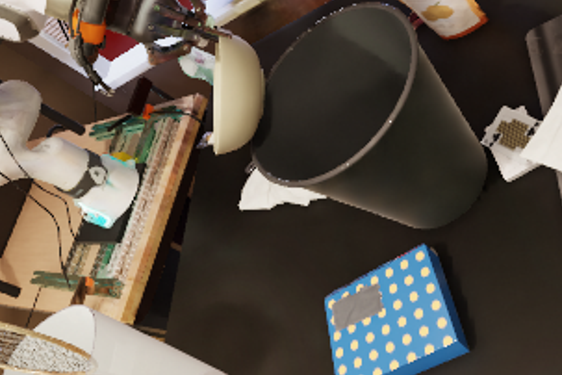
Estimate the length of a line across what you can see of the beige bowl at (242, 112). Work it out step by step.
Real size ≈ 14.1 cm
Opposite edges: (239, 37), (239, 146)
Apparent size = 146 - 37 = 109 px
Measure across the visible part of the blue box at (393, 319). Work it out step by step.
Real size ≈ 19.1 cm
Opposite edges: (332, 345), (450, 296)
Apparent size = √((450 - 332)² + (345 - 296)²) = 128 px
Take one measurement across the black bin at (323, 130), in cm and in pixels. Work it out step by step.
Real size ≈ 31.4 cm
Opposite edges: (269, 74), (478, 140)
Apparent size = √((478 - 269)² + (140 - 74)²) = 219 px
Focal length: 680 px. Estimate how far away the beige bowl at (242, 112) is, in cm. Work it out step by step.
Depth = focal length · real size / apparent size = 680 · 14.1 / 109 = 88.0 cm
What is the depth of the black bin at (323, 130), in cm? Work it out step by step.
Depth = focal length · real size / apparent size = 680 · 31.4 / 219 = 97.5 cm
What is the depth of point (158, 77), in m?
2.780
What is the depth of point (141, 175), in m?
1.691
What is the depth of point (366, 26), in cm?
96.6
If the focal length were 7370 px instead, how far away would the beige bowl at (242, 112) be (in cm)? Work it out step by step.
Depth = focal length · real size / apparent size = 7370 · 14.1 / 109 = 953.4 cm
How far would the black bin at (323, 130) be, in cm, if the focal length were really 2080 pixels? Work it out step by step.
Depth = focal length · real size / apparent size = 2080 · 31.4 / 219 = 298.2 cm
